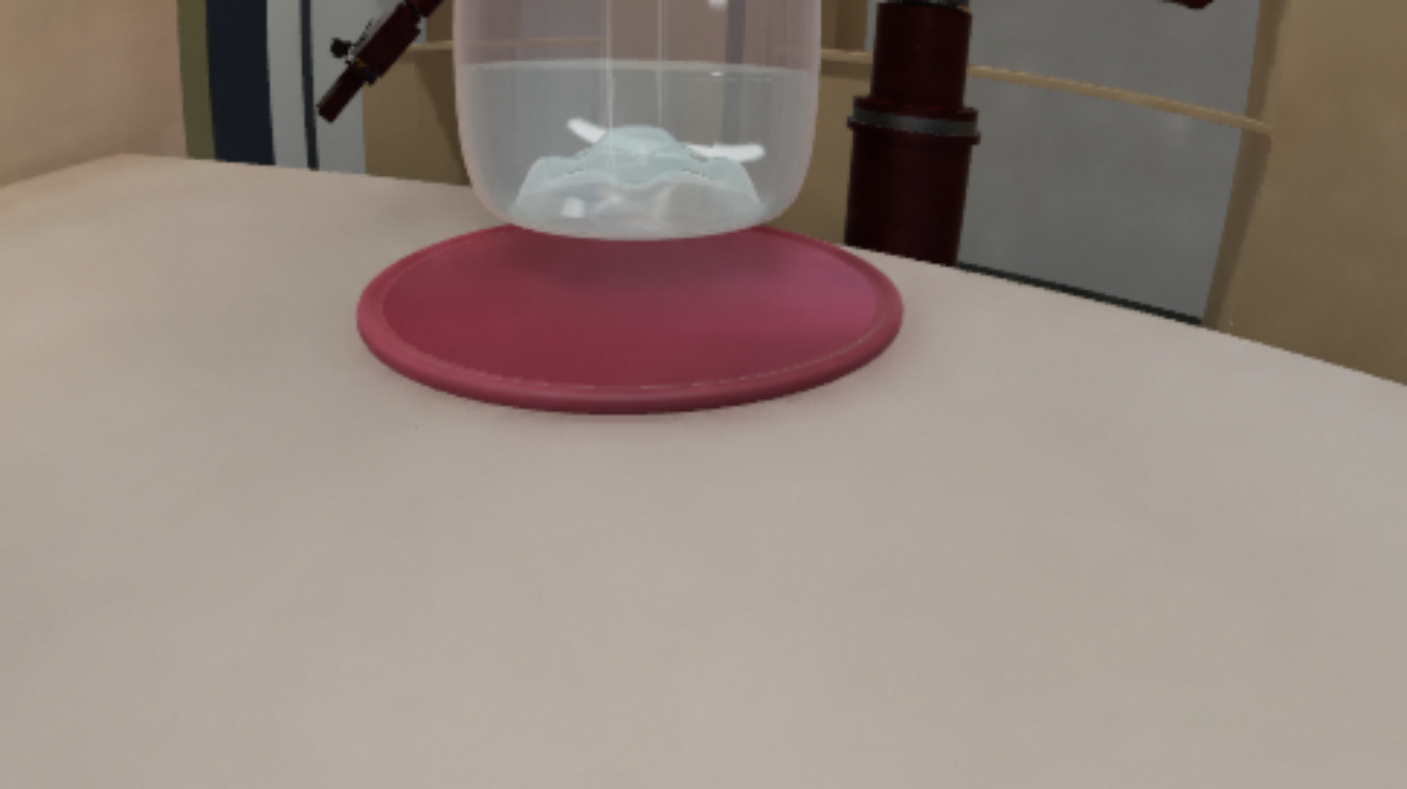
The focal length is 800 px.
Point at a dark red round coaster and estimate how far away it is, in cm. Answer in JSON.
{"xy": [599, 352], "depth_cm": 10.3}
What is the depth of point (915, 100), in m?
0.75
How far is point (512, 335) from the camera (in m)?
0.11
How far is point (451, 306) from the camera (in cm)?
11.6
